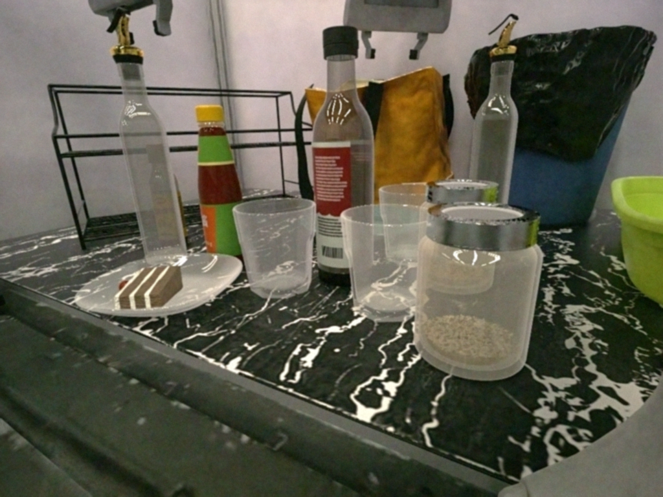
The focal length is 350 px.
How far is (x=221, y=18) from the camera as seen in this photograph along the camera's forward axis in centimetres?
97.2

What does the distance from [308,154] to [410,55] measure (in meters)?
0.389

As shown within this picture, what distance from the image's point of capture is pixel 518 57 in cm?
49.9

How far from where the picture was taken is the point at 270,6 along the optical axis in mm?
918

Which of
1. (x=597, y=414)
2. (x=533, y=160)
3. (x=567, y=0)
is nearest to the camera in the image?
(x=597, y=414)

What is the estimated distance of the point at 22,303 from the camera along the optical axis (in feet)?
1.273

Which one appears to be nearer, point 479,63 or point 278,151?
point 479,63

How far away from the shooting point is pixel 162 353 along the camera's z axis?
29.0 cm

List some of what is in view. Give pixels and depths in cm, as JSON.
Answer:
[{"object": "glass jar", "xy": [486, 331], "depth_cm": 21.6}, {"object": "bin", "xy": [556, 59], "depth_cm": 46.9}, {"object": "clear glass bottle", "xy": [155, 228], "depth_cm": 44.8}, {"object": "clear glass cup", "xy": [271, 264], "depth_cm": 34.0}]

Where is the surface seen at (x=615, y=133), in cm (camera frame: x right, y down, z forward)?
(43.0, -17.4, 52.8)

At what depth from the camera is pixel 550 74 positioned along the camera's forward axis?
477mm

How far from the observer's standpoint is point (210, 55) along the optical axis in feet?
3.291

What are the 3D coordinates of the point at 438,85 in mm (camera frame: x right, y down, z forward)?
(205, -313, 667)

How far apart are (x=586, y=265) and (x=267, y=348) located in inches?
15.09

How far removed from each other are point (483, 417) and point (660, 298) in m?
0.238

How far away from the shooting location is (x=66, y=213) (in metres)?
0.741

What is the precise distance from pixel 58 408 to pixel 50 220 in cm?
66.9

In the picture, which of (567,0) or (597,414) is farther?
(567,0)
